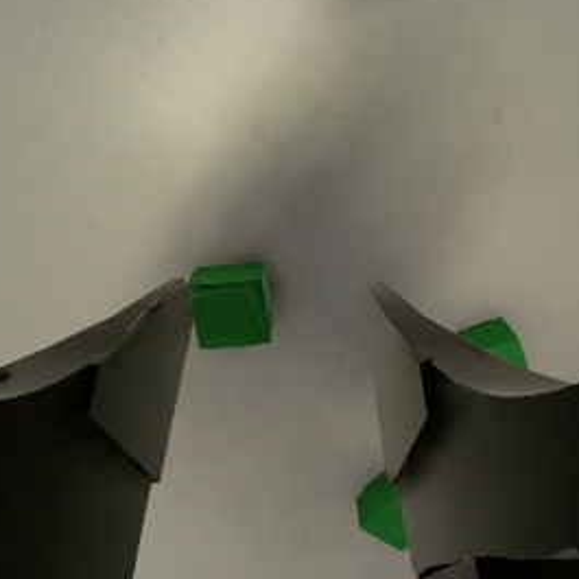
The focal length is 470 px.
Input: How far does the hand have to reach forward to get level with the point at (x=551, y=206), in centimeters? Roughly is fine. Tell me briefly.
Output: 6 cm or so.
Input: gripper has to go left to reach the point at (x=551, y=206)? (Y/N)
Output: N
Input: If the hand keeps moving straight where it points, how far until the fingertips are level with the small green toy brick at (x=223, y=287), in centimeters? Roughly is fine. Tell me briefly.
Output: Roughly 3 cm.
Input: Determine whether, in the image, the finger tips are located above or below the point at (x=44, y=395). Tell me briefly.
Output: In the image, the finger tips are above the point at (x=44, y=395).
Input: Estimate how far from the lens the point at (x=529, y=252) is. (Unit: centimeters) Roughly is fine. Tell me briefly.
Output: Around 22 cm.
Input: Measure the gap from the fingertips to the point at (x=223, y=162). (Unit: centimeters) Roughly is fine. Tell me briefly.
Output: The gap is 7 cm.
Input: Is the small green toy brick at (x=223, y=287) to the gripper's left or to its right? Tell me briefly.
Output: The answer is left.
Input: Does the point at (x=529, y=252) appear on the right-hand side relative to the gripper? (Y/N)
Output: Y
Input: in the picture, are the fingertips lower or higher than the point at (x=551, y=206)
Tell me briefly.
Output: In the picture, the fingertips appear lower than the point at (x=551, y=206).
